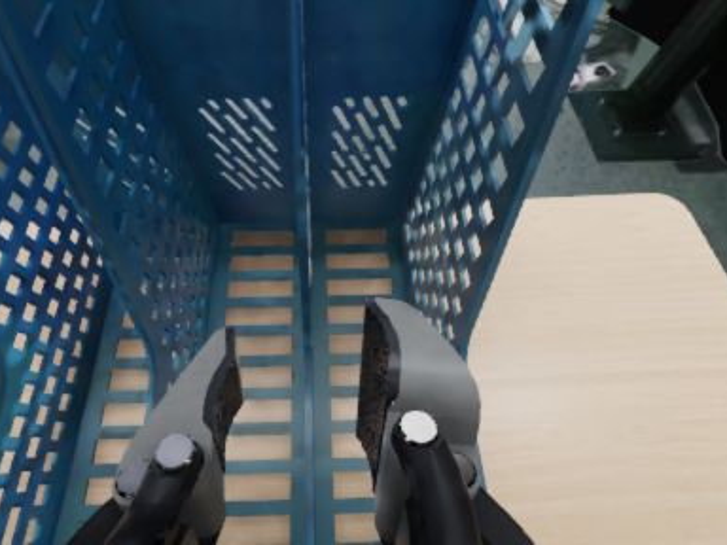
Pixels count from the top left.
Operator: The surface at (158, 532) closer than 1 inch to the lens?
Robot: No.
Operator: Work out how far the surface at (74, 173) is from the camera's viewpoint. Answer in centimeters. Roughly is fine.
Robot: Roughly 13 centimeters.
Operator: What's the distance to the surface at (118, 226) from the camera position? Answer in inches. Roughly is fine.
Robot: 12 inches, roughly.
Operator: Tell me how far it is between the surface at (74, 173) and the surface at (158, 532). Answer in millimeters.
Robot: They're about 124 millimeters apart.
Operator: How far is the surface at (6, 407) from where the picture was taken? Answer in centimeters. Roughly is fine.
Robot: About 19 centimeters from the camera.
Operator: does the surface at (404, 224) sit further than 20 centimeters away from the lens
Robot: Yes.
